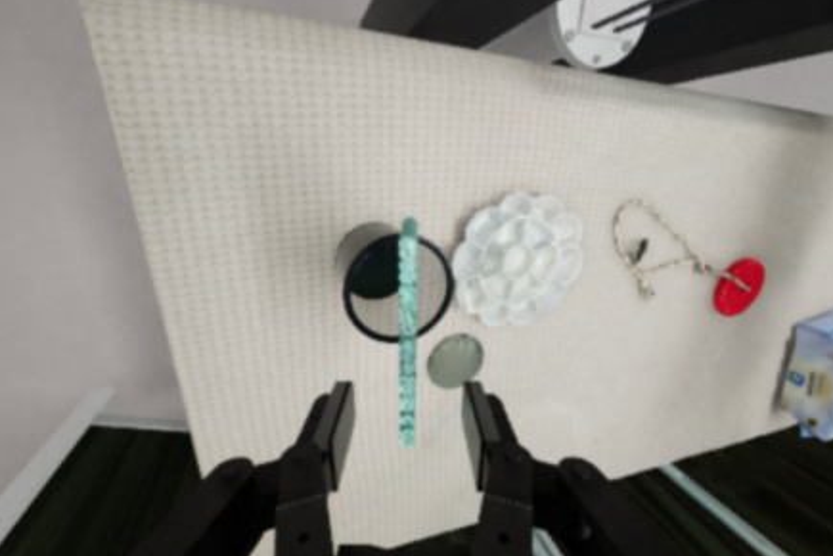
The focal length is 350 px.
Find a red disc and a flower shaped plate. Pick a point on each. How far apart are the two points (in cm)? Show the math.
Red disc: at (730, 300), depth ≈ 55.7 cm
Flower shaped plate: at (504, 282), depth ≈ 41.9 cm
Gap across the image ≈ 39.7 cm
Depth gap = 55.7 − 41.9 = 13.8 cm
Distance = √(gap across the image² + depth gap²) = √(39.7² + 13.8²) = 42.0 cm
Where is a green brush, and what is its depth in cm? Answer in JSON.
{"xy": [405, 277], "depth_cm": 16.7}
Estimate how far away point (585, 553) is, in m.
0.10
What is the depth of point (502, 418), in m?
0.13
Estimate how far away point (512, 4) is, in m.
0.46
